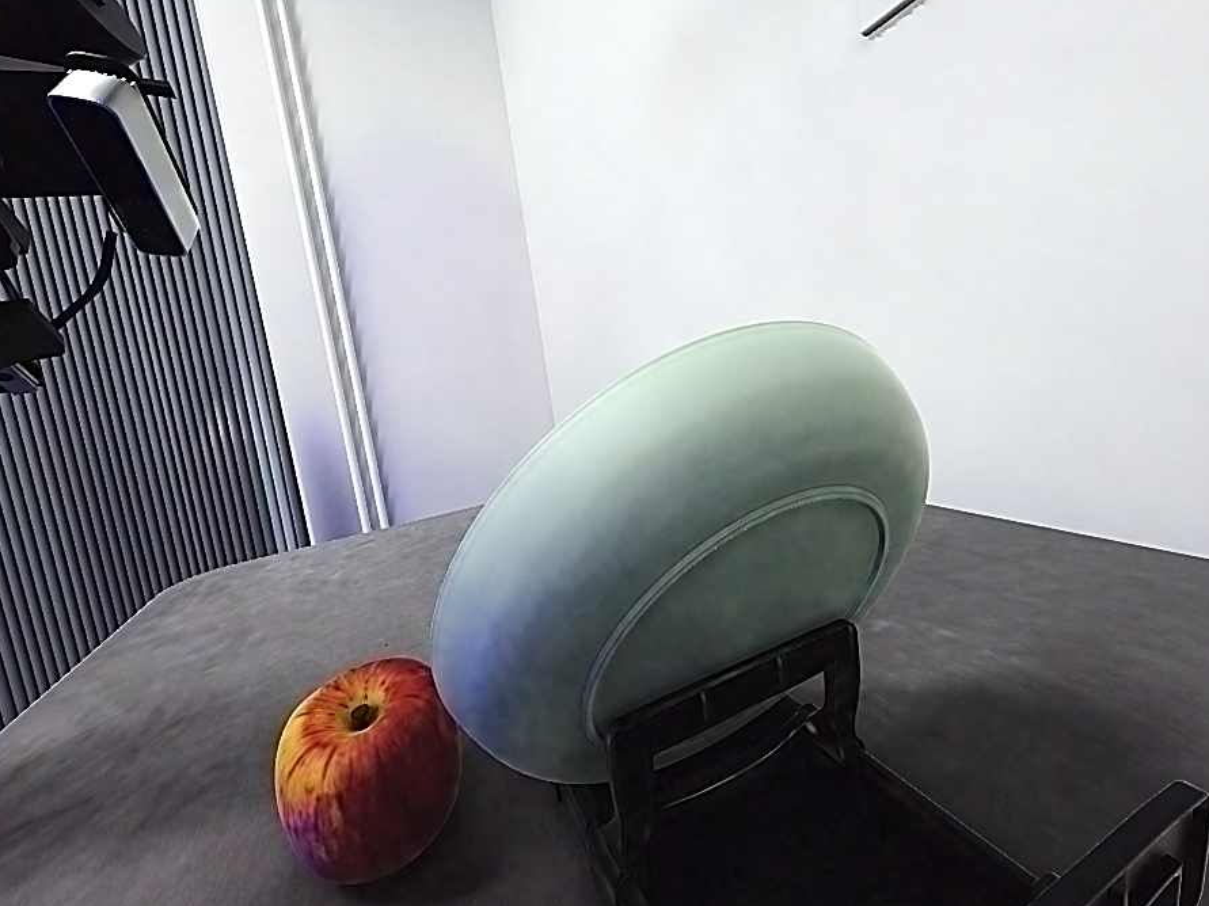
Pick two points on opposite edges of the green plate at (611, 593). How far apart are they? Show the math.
Actual size ~ 15.7 cm
Opposite edges: (437, 691), (909, 394)
Size in the image = sqrt((909 - 437)**2 + (691 - 394)**2) = 558 px
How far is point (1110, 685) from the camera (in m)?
0.215
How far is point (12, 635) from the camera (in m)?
1.111
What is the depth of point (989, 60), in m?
0.360
